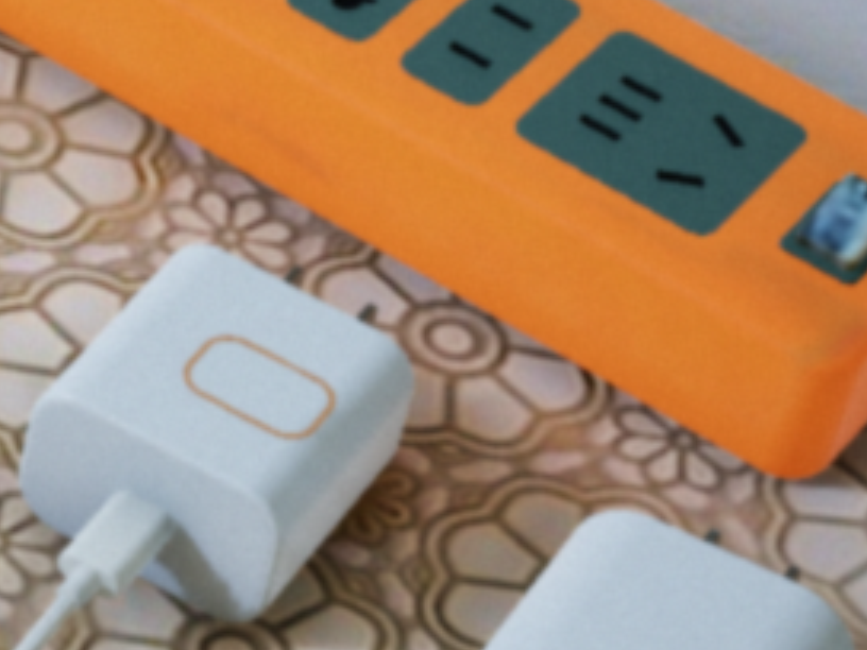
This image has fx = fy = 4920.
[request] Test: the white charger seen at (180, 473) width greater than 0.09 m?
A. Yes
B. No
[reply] B.
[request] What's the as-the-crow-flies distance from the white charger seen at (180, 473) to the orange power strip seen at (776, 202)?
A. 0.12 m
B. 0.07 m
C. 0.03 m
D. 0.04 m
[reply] A.
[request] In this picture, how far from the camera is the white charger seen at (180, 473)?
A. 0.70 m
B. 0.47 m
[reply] A.
